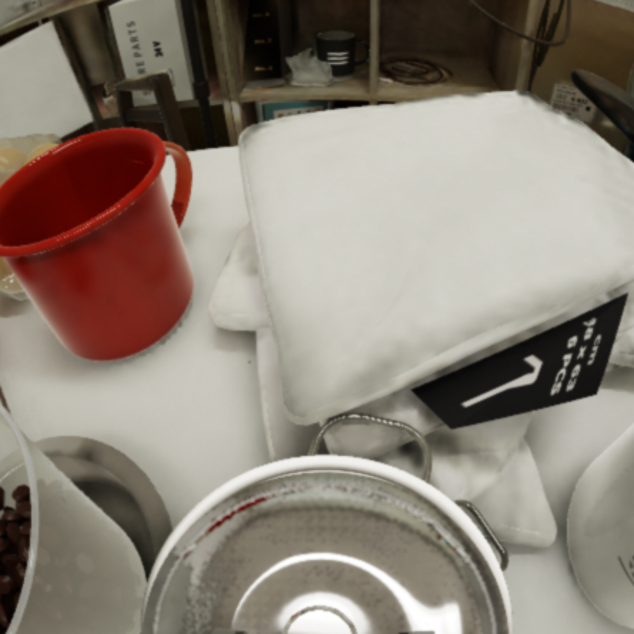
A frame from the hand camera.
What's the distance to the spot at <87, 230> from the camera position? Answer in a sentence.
The depth is 0.146 m.
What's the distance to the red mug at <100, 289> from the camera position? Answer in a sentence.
The depth is 0.171 m.
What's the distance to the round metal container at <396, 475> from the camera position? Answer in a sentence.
The depth is 0.123 m.
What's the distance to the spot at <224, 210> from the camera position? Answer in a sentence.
The depth is 0.279 m.
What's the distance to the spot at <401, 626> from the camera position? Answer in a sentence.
The depth is 0.088 m.
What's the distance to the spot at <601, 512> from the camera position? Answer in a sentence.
The depth is 0.118 m.
